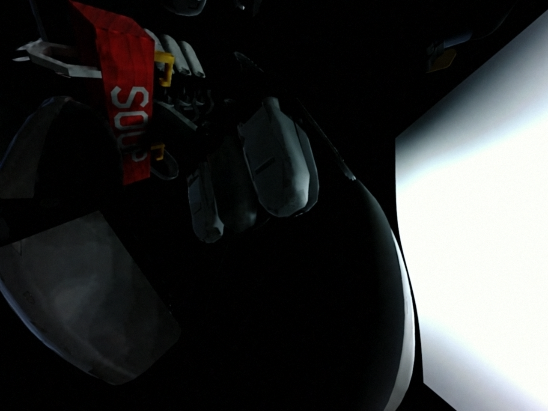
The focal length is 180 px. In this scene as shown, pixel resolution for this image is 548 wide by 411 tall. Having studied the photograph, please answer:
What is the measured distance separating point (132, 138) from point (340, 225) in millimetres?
113

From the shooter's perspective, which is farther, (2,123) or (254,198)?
(2,123)

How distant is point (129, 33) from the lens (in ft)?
0.216

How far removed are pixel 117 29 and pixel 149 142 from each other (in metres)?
0.053

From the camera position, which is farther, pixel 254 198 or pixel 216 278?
pixel 216 278

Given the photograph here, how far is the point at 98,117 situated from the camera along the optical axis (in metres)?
0.074

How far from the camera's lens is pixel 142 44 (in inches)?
2.77

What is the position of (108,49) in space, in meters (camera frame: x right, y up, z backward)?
(-0.059, 0.056, -0.064)

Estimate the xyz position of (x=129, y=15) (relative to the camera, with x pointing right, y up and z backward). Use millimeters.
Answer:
(-120, 158, -149)

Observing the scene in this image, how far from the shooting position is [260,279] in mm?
74

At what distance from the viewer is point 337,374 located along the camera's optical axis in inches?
1.60

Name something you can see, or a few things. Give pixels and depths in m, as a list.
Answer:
- red slat (123, 44): 0.066 m

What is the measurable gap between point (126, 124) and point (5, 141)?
365 millimetres

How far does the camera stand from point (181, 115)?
0.107 m

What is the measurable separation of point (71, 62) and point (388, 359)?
0.238 m

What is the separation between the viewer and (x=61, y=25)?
0.393 ft

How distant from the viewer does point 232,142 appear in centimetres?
6.1

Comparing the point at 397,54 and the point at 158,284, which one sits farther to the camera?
the point at 397,54
